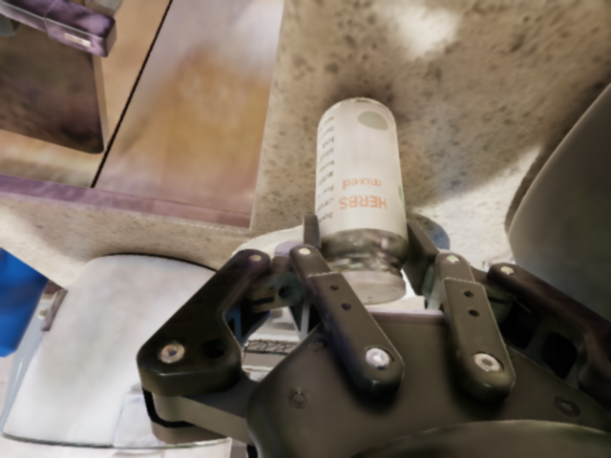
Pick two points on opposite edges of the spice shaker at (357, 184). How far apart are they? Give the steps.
Real span ~ 10.9 cm
Opposite edges: (348, 99), (370, 305)
Span in the image = sqrt((370 - 348)**2 + (305 - 99)**2) = 207 px
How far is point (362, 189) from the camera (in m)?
0.15
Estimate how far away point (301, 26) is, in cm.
15.8
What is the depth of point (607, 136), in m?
0.16
